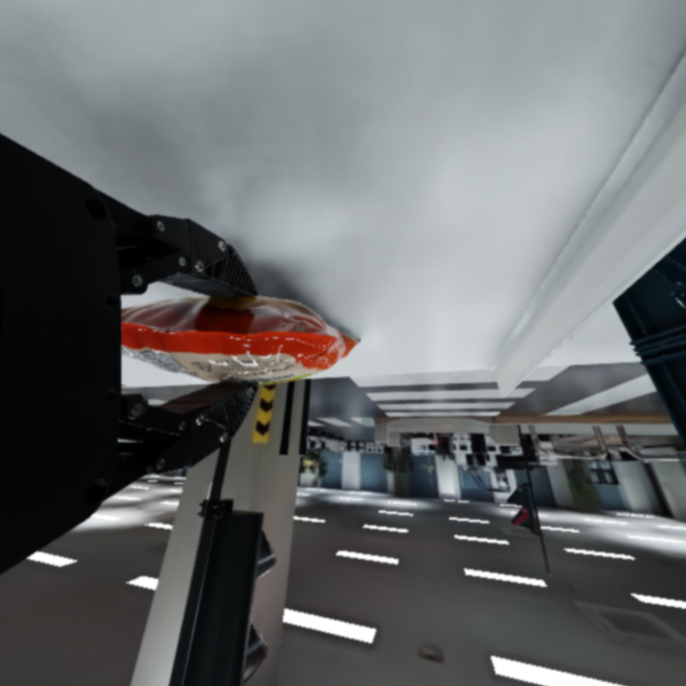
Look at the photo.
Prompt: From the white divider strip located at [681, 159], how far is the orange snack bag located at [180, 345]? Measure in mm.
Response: I get 238 mm.

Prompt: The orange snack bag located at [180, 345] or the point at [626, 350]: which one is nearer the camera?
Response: The orange snack bag located at [180, 345] is closer.

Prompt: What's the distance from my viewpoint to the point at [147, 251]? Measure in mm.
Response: Approximately 107 mm.

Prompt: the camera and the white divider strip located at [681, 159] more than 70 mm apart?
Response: yes

